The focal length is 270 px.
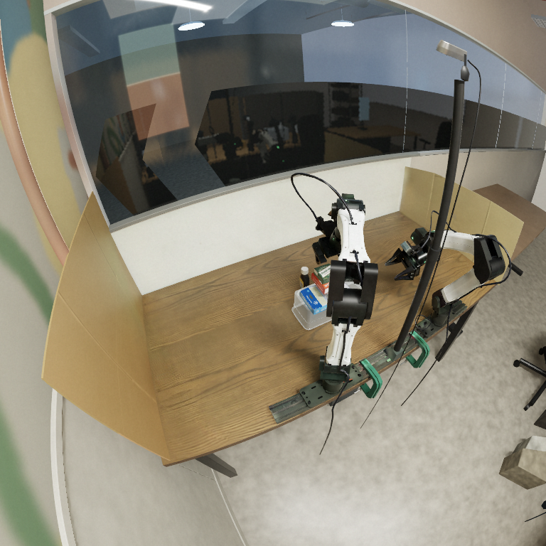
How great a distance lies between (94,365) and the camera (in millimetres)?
479

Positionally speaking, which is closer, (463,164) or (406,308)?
(406,308)

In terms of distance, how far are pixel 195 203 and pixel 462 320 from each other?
1.53m

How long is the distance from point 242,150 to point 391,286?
870mm

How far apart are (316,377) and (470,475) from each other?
1264mm

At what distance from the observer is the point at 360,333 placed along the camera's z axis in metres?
0.94

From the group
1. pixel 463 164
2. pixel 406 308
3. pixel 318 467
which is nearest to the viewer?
pixel 406 308

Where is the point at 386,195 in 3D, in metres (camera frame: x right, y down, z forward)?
(0.690, -0.473, 1.493)

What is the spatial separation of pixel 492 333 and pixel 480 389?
0.56 metres

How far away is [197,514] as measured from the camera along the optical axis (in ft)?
2.02

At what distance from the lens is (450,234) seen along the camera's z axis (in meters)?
0.73

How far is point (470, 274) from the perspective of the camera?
671 mm

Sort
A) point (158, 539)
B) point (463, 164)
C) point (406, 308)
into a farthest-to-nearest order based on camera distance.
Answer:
point (463, 164), point (406, 308), point (158, 539)

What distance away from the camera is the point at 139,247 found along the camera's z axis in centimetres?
105.6

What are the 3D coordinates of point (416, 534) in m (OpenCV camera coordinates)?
(0.725, 1.320, 0.748)

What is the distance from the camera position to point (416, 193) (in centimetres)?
141.7

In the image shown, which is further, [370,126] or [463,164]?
[463,164]

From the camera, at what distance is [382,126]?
1.23 meters

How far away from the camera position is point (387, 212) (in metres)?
1.58

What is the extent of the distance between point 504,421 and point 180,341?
197.0cm

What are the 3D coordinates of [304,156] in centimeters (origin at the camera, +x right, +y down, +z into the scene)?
(14.8, -54.7, 117.3)

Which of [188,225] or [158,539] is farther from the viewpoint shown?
[188,225]

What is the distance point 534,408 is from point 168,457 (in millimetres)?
2204
